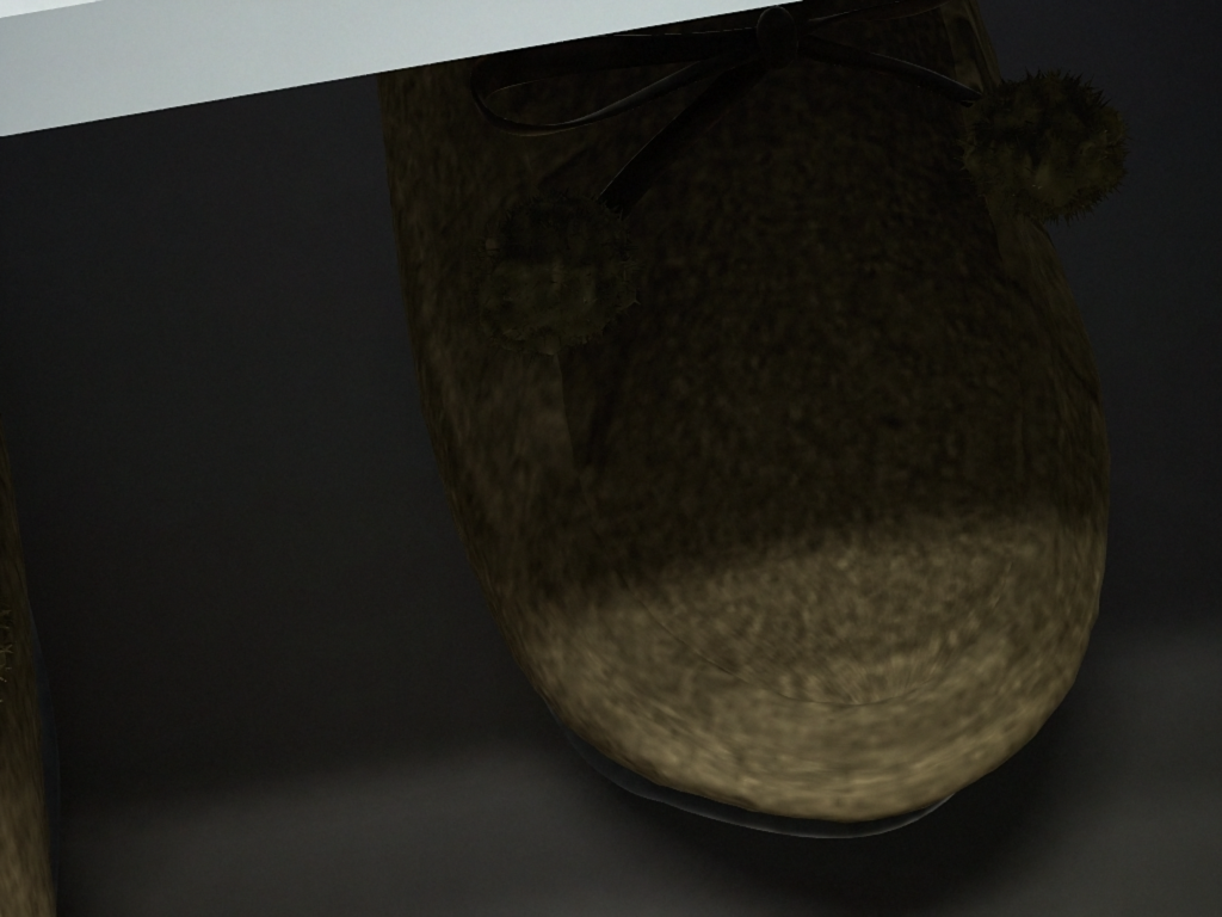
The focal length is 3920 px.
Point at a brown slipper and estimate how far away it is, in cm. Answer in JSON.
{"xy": [869, 435], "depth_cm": 47.4}
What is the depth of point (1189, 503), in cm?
53.9
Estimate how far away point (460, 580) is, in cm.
54.0
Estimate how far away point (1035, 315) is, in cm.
49.1
